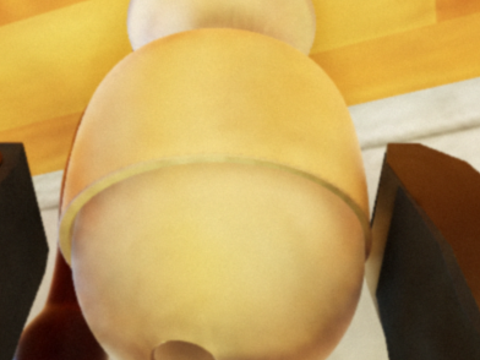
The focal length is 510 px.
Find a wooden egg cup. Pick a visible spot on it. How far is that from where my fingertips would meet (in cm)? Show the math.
Where the fingertips would meet: at (205, 204), depth ≈ 8.3 cm
Wooden egg cup: at (206, 52), depth ≈ 7.3 cm
Ahead = object depth - fingertip depth = 7.3 - 8.3 = -1.0 cm
Right of the fingertips ≈ 0.1 cm
Down from the fingertips ≈ -2.3 cm
Straight-line distance = sqrt(ahead^2 + right^2 + down^2) = sqrt((-1.0)^2 + 0.1^2 + (-2.3)^2) = 2.5 cm
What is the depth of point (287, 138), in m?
0.065
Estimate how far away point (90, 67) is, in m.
0.126
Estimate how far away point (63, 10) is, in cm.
11.4
